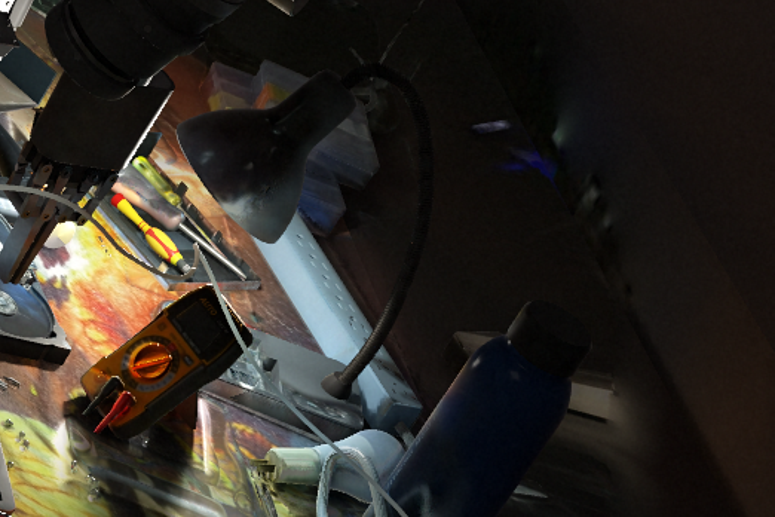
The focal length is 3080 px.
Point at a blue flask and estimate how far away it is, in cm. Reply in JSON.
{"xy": [499, 446], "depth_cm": 234.3}
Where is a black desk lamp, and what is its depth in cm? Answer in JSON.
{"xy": [224, 153], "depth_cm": 248.1}
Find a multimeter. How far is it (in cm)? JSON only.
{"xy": [175, 381], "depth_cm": 239.8}
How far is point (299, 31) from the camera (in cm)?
323.1
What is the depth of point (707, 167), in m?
3.219
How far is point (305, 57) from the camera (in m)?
3.181
